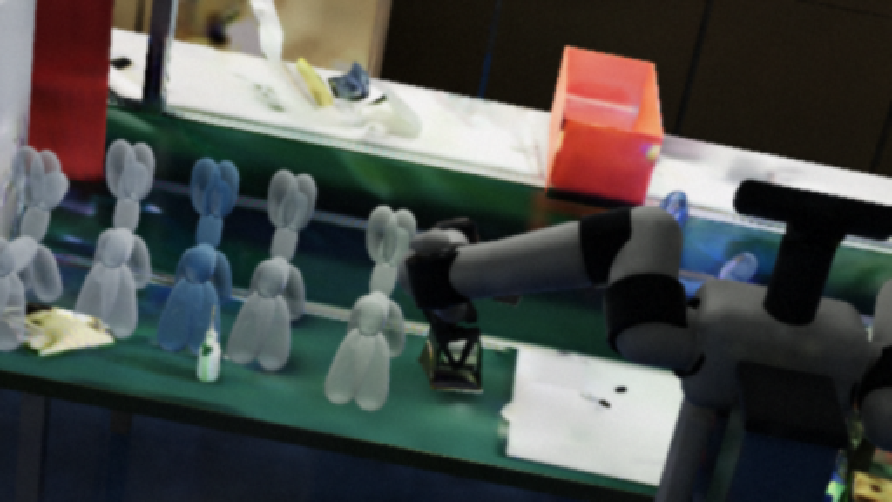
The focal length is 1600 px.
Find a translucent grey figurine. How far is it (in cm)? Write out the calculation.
Pixel: (107, 291)
Endpoints: (104, 329), (143, 143)
Apparent span = √((143 - 104)² + (329 - 143)²) = 190 px
Real span ≈ 29.0 cm
Depth = focal length × real span / apparent span = 1600 × 29.0 / 190 = 244.2 cm
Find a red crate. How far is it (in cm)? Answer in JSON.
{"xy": [587, 138], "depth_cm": 312.9}
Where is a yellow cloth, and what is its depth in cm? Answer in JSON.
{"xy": [47, 335], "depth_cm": 238.9}
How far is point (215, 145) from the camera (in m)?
3.150
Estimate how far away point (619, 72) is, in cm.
353.7
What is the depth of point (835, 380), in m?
1.804
